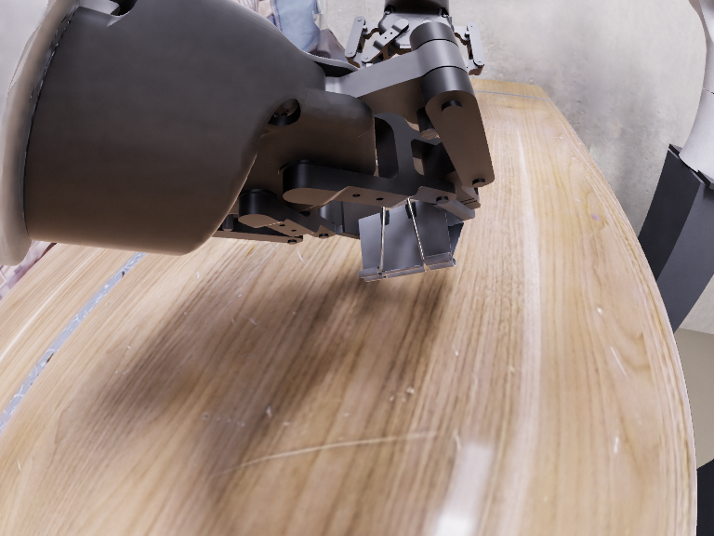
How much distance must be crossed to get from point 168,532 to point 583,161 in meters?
0.526

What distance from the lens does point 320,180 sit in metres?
0.090

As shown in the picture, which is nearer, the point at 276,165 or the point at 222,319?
the point at 276,165

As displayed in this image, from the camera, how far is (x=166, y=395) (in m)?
0.163

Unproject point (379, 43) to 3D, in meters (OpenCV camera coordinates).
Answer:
(0.024, -0.233, 0.281)

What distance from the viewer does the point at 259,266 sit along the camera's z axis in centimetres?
24.5

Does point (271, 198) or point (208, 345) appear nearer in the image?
point (271, 198)

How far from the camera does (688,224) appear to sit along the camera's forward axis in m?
0.342

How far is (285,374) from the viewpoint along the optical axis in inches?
6.69

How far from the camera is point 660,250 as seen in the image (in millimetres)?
426

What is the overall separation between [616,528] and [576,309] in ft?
0.442

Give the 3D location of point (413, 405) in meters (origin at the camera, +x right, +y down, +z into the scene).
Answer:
(0.028, 0.067, 0.148)

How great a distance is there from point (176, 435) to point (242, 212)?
131 mm

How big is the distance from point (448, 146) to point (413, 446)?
0.125 m

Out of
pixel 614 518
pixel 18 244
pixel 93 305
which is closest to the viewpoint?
pixel 18 244

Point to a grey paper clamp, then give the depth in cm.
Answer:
(392, 234), 16.0 cm

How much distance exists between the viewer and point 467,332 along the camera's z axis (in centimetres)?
17.7

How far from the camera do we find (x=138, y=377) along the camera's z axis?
0.568 ft
